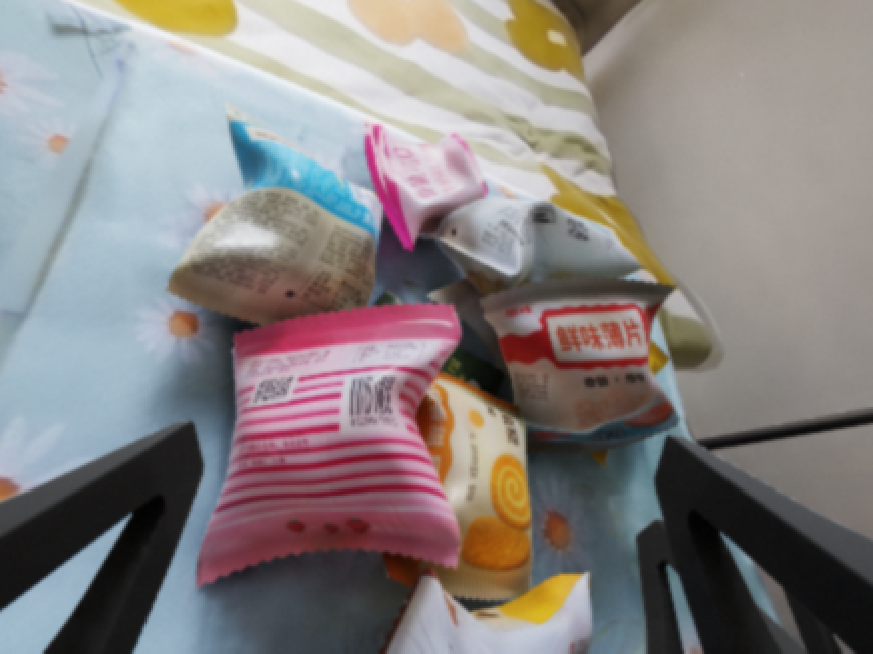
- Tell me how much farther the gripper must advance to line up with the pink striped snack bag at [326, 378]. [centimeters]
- 9.5 cm
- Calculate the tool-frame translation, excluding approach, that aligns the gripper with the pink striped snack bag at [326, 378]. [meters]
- Left by 0.049 m, down by 0.047 m
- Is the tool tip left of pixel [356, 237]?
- No
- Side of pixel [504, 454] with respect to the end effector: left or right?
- Right
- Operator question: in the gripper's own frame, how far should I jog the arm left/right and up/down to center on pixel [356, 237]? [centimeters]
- Left by 4.7 cm, down by 1.3 cm
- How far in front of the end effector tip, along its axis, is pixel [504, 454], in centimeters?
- 11.9 cm
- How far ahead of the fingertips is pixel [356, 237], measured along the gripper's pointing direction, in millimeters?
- 176 mm
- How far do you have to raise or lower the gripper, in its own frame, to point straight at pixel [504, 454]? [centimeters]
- Down by 11.2 cm
